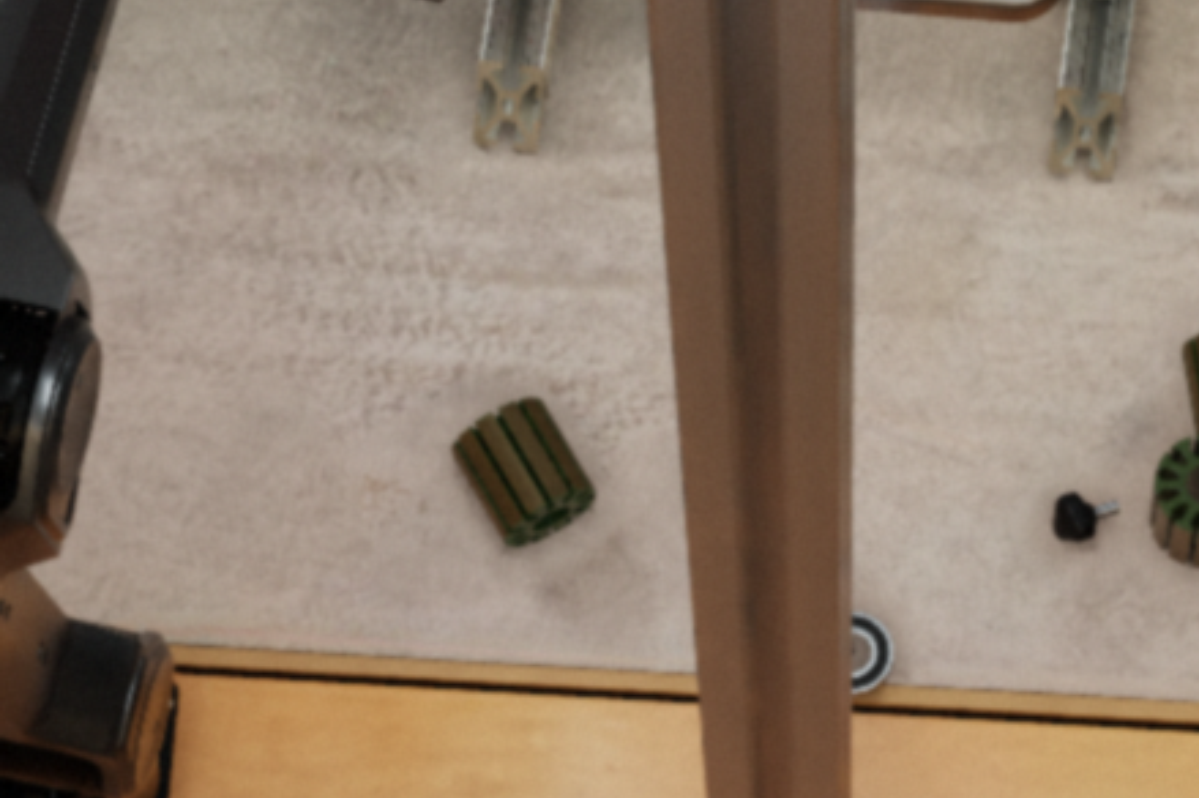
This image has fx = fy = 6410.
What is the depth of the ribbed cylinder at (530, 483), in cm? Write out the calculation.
True size ≈ 5.5 cm
Opposite edges: (487, 412), (558, 530)
Apparent size = √((558 − 487)² + (530 − 412)²) = 138 px
Depth = focal length × true size / apparent size = 6410 × 5.5 / 138 = 255.5 cm
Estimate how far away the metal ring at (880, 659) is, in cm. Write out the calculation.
True size ≈ 2.9 cm
Opposite edges: (872, 618), (872, 694)
Apparent size = 694 − 618 = 76 px
Depth = focal length × true size / apparent size = 6410 × 2.9 / 76 = 244.6 cm
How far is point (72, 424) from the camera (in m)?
2.020
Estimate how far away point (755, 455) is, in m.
1.601
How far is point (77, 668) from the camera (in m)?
2.230
